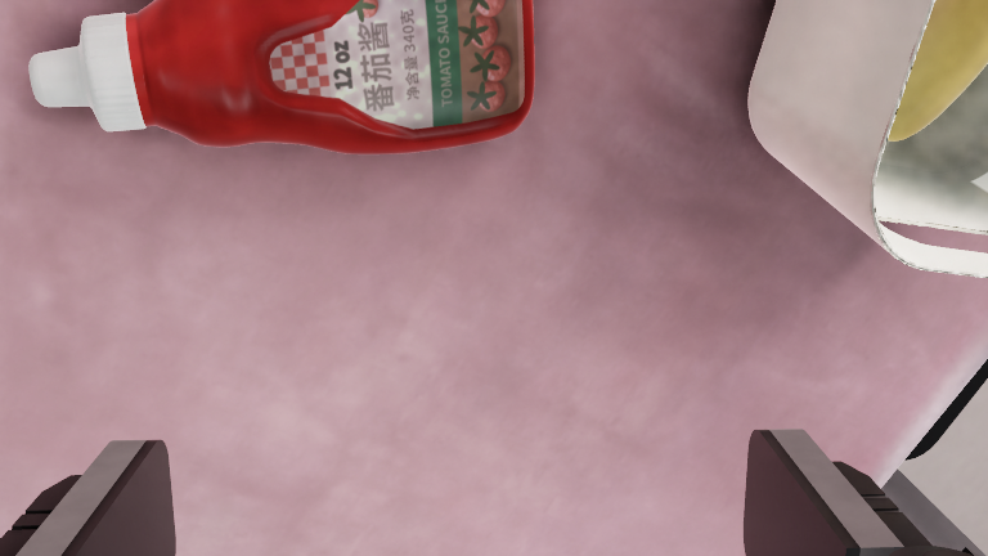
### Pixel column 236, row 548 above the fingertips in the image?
No.

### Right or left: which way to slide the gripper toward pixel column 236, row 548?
For pixel column 236, row 548, it's left.

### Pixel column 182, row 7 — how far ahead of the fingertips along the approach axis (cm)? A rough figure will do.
21 centimeters in the pointing direction.

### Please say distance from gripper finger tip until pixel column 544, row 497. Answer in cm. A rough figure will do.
roughly 36 centimeters

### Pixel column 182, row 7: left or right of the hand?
Pixel column 182, row 7? left.

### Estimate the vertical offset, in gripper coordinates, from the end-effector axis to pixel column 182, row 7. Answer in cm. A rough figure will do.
It's 7 centimeters up in the gripper's frame.

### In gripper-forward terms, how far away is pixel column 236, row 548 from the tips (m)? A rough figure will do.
0.29 meters along the approach axis.

